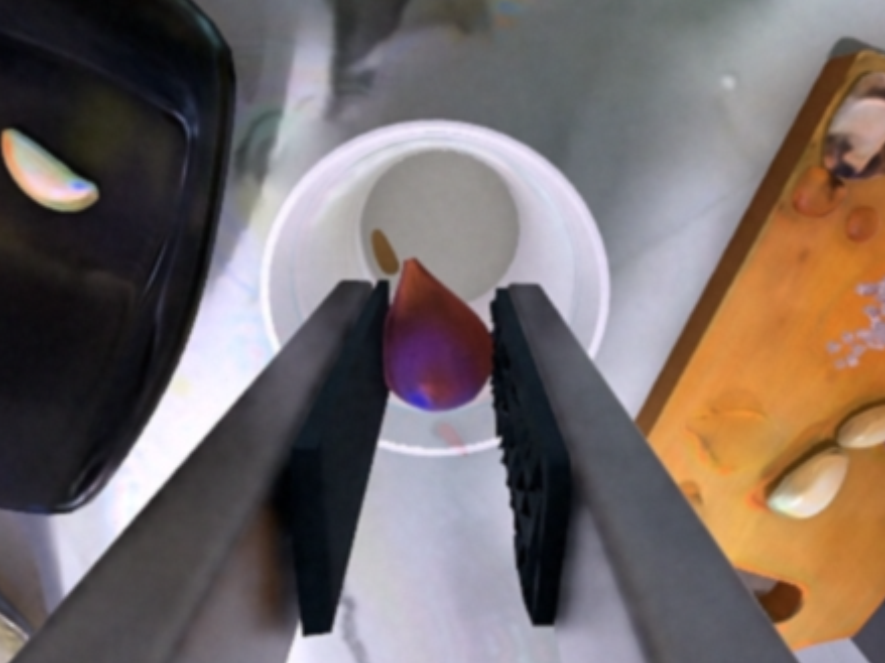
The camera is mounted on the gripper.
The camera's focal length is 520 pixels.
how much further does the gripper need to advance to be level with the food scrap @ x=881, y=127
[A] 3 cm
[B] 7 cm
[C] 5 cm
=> B
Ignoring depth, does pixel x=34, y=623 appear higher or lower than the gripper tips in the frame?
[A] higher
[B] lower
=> B
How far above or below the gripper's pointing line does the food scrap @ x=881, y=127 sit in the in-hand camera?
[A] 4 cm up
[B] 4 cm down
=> A
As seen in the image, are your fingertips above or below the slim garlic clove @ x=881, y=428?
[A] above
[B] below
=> A
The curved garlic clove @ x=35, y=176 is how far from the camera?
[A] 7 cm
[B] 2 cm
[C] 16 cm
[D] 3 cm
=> C
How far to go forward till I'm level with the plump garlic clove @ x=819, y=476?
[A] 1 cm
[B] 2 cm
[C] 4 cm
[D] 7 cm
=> D
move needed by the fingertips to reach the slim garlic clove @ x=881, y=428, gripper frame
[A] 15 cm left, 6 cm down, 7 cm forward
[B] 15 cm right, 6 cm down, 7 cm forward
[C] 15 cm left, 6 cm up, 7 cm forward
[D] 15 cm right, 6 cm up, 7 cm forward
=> B
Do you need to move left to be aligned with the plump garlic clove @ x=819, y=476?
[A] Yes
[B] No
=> B
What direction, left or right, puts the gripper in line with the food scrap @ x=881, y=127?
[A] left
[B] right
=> B
